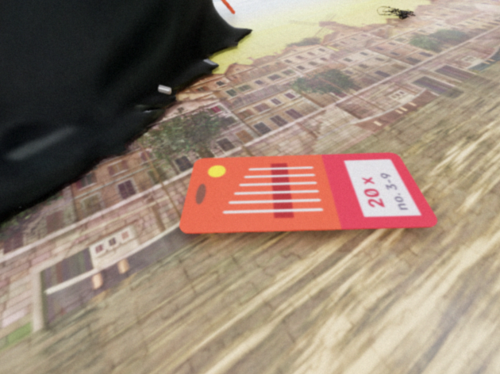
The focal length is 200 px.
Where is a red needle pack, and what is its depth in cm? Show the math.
Position in the image: (237, 207)
Edge pixels: (186, 195), (419, 189)
Size in pixels = √((419 - 186)² + (195 - 189)²) = 233 px
Physical size ≈ 9.4 cm
Distance from the camera = focal length × physical size / size in pixels = 200 × 9.4 / 233 = 8.1 cm
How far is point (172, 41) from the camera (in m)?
0.145
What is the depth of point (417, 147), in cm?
10.2
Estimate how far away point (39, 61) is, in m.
0.094
